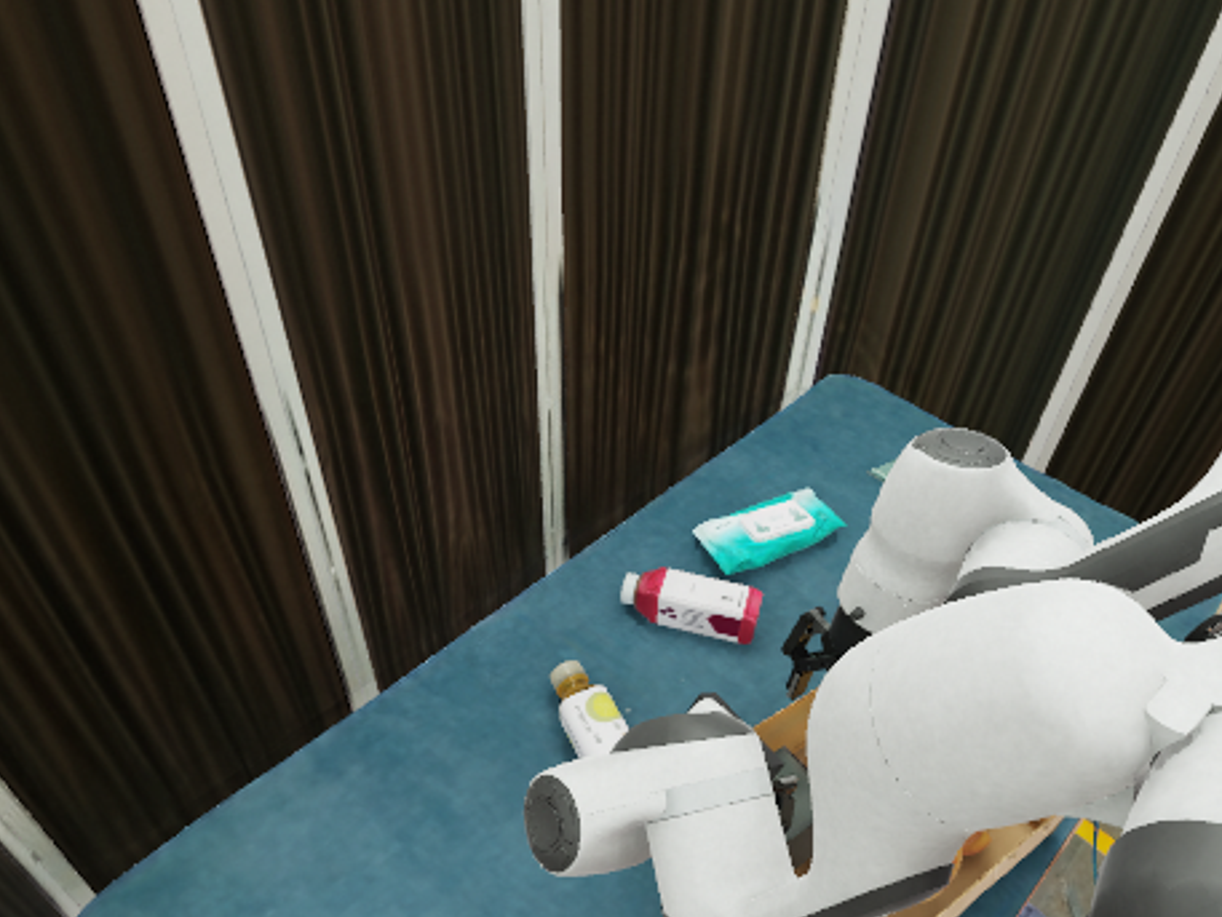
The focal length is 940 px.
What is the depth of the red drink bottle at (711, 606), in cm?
121.1
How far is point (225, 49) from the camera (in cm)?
91.3
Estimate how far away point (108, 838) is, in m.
1.381
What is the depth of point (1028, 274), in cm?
181.4
